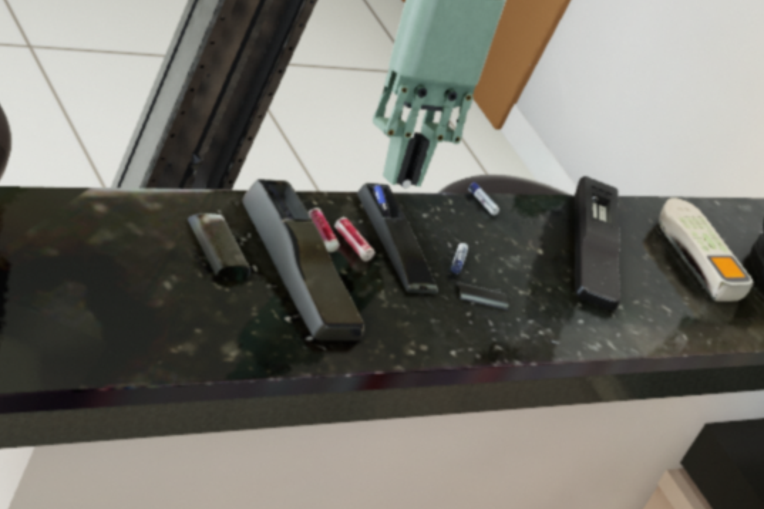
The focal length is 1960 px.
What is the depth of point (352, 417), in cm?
181.1
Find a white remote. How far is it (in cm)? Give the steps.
Pixel: (724, 282)
Edges: (666, 202), (740, 299)
Apparent span = √((740 - 666)² + (299 - 202)²) = 122 px
Physical span ≈ 14.4 cm
Depth = focal length × physical span / apparent span = 1960 × 14.4 / 122 = 231.3 cm
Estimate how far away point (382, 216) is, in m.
1.963
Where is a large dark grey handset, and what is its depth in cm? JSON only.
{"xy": [292, 258], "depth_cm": 182.7}
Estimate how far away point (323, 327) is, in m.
1.779
